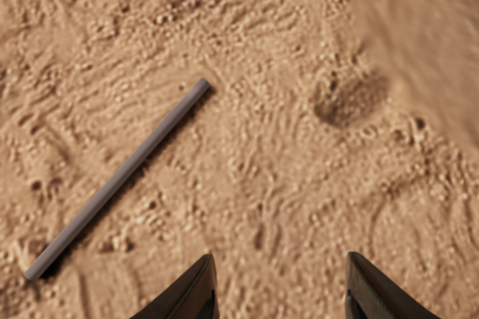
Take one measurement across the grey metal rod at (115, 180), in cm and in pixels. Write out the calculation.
Real size: about 20.2 cm
Opposite edges: (28, 278), (206, 80)
Apparent size = sqrt((206 - 28)^2 + (278 - 80)^2) = 266 px
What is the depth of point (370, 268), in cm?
8.0
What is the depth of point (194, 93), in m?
0.224
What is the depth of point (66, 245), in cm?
20.3
